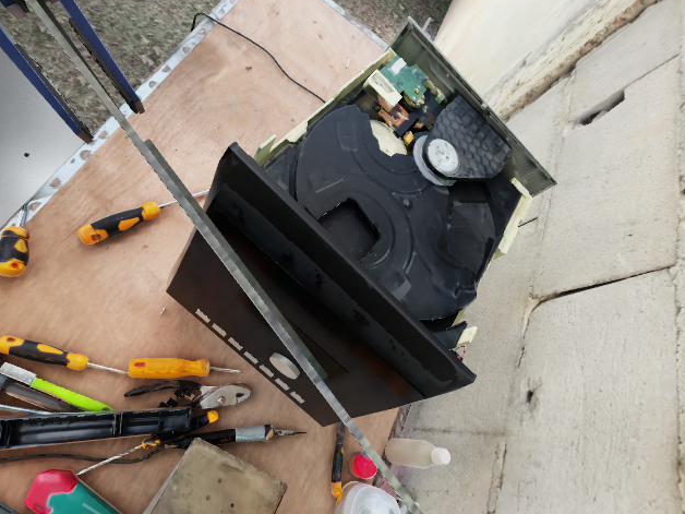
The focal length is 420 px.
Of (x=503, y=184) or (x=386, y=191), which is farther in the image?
(x=503, y=184)

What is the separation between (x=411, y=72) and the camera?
0.492m

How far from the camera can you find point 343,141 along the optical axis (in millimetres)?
420

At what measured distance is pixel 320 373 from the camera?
0.361ft

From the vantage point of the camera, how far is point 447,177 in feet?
1.480

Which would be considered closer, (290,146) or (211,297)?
(290,146)

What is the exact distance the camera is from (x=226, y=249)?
0.368 feet

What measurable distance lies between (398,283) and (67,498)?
41.4 cm

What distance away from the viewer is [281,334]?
102 millimetres

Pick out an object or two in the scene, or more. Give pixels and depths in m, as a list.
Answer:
- black plastic tray (145,421): 0.491 m
- greyish beige block (221,481): 0.458 m

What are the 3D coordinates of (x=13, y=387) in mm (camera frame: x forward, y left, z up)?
(455, 356, -142)

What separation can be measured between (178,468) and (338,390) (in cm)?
19.6

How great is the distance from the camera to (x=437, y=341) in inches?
13.69

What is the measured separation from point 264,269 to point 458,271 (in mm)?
201

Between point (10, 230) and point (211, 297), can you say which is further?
point (10, 230)

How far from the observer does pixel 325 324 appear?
362mm

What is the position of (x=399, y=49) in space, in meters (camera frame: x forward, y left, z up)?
(0.511, -0.070, 0.251)

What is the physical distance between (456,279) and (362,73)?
0.251 m
